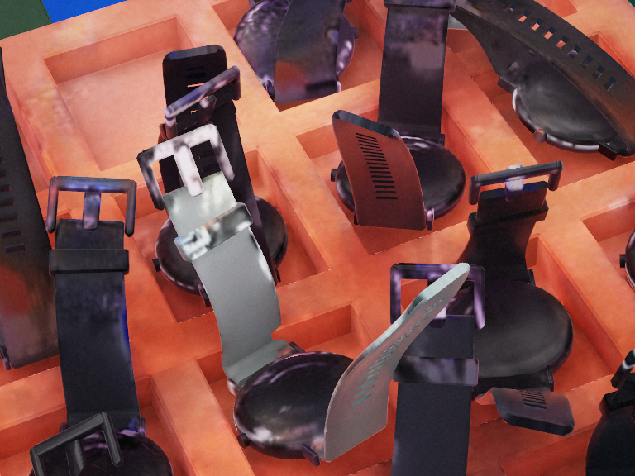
Q1. How far apart are pixel <387, 340> and pixel <465, 363> in real space, point to point?
(1) 35mm
(2) 63mm
A1. (2)

Q2. Which is nearer to us in this shot, pixel <97, 303> or pixel <387, 340>?
(1) pixel <387, 340>
(2) pixel <97, 303>
A2. (1)

Q3. From this vantage point, how far off is pixel <443, 11>?
(1) 1781mm
(2) 682mm
(3) 1102mm
A3. (2)

Q4. Not the pixel distance, the real one: how far is pixel <355, 445> from pixel <97, 303>?
(1) 55mm
(2) 91mm
(3) 33mm
(4) 151mm
A4. (2)

Q5. I need to know which is nearer the camera, pixel <355, 445> or pixel <613, 42>.
(1) pixel <355, 445>
(2) pixel <613, 42>
A5. (1)

Q6. What distance separates pixel <443, 11> from pixel <613, 42>?
(1) 116mm
(2) 75mm
A6. (2)

Q7. Looking at this photo, what's the depth of pixel <465, 363>?
(1) 1016mm
(2) 572mm
A7. (2)

